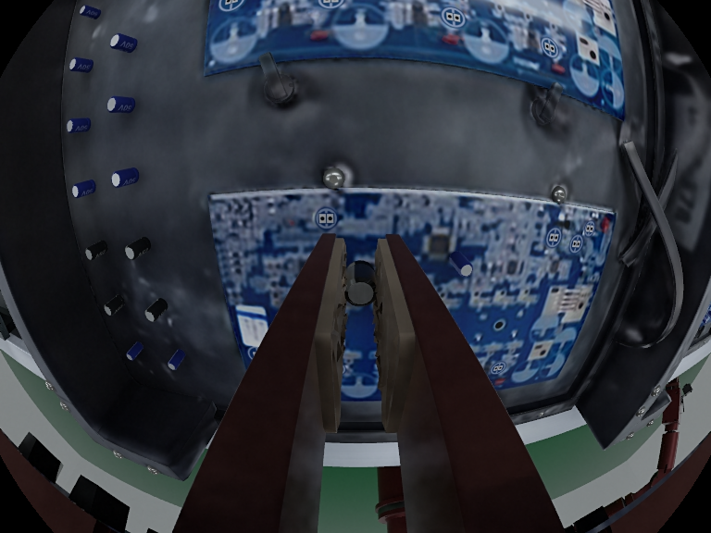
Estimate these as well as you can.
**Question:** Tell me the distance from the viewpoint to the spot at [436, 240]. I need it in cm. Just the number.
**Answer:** 8.8

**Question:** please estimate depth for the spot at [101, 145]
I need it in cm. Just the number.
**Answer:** 7.2

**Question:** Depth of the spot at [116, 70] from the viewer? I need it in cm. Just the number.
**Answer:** 6.0

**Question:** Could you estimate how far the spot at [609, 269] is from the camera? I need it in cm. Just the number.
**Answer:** 9.4

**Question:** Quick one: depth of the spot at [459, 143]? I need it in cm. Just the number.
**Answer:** 7.7

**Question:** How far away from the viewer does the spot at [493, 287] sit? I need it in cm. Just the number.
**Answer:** 9.5

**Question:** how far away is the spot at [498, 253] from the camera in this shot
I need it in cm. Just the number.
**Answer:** 9.0

